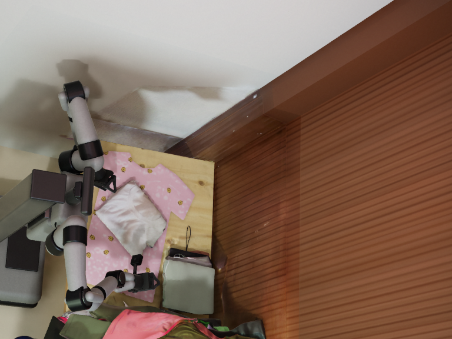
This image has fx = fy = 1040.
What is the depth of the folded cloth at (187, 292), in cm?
437.2
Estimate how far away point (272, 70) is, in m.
3.95
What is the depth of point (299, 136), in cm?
403.8
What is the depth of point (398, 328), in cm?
329.3
